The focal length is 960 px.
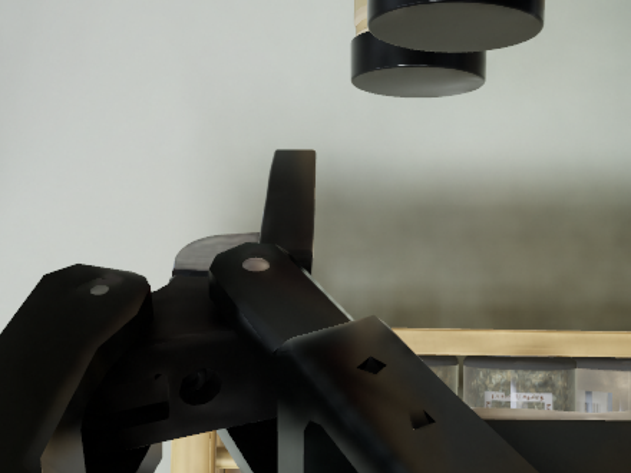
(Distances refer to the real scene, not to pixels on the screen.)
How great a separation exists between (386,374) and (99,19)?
39.3cm

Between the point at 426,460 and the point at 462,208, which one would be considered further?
the point at 462,208

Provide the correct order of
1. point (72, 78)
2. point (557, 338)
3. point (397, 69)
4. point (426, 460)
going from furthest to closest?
point (72, 78), point (557, 338), point (397, 69), point (426, 460)

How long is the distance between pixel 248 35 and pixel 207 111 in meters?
0.04

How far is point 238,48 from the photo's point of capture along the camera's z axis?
0.46 metres

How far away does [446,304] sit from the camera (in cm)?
45.4

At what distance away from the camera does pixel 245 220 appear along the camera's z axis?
17.80 inches

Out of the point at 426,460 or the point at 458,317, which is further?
the point at 458,317

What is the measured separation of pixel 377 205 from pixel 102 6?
6.26 inches

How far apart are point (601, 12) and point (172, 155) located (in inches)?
8.68

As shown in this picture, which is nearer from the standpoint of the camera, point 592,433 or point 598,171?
point 592,433

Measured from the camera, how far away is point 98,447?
0.12 metres

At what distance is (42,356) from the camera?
10.4 centimetres

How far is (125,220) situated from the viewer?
44.9cm

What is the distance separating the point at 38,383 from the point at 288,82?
1.213 feet

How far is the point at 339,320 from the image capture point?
11.1 centimetres

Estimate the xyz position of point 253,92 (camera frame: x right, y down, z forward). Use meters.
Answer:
(-0.029, -0.068, 0.457)

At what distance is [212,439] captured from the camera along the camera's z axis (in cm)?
35.0

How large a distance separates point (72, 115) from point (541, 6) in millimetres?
257

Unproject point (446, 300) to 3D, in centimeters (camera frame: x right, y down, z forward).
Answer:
(6.2, 3.0, 45.4)

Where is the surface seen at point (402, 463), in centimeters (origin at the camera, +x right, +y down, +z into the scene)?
(0.8, 2.0, 8.4)

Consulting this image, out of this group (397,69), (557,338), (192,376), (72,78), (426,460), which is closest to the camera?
(426,460)

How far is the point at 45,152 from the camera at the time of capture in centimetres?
45.0
